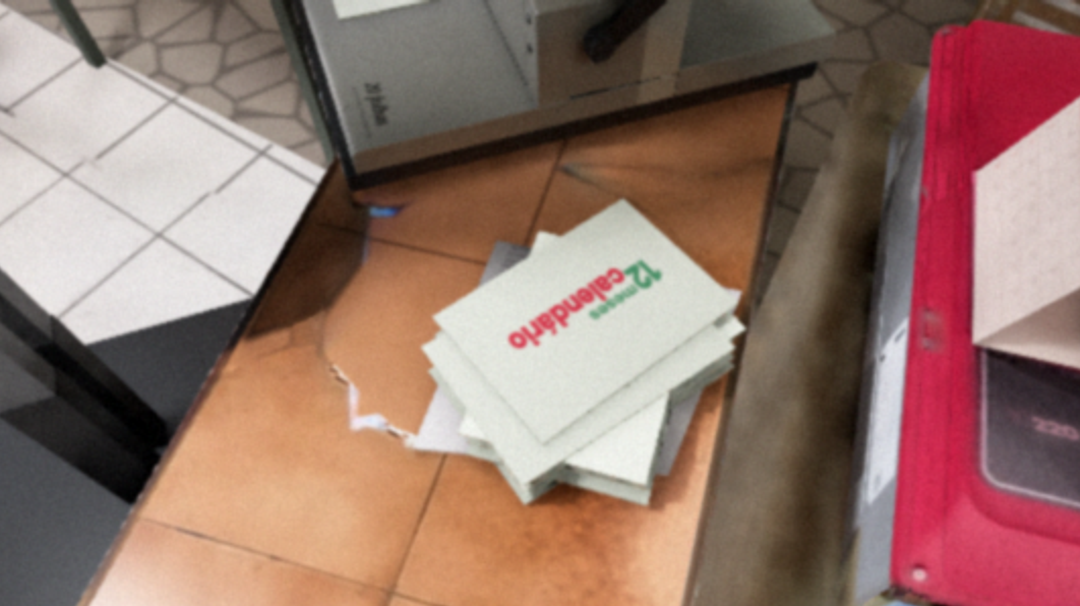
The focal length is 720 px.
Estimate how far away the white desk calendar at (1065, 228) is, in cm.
58.6
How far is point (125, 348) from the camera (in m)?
1.429
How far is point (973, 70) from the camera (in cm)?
73.0
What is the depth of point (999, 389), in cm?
56.8
